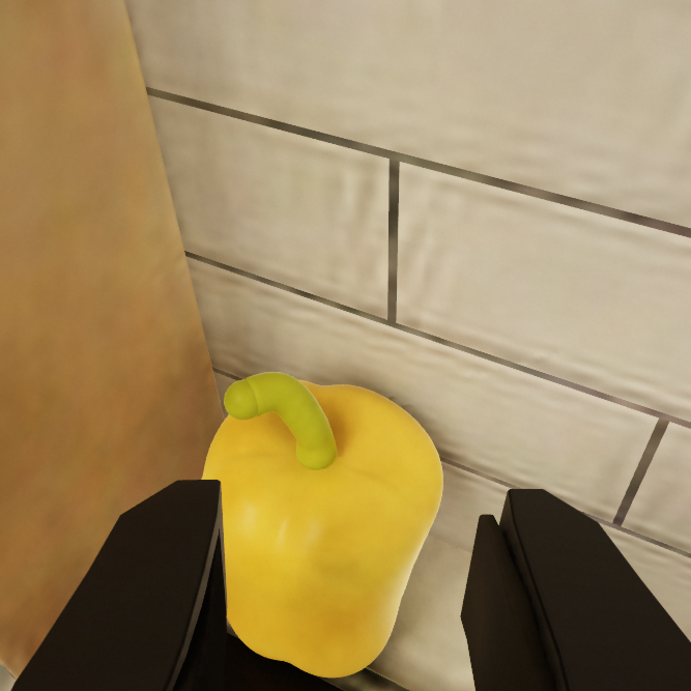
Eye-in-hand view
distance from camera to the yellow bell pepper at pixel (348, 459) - 152 millimeters
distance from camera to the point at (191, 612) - 80 millimeters
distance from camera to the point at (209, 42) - 122 millimeters
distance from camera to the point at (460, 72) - 107 millimeters
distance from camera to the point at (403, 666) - 181 millimeters
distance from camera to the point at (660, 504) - 152 millimeters
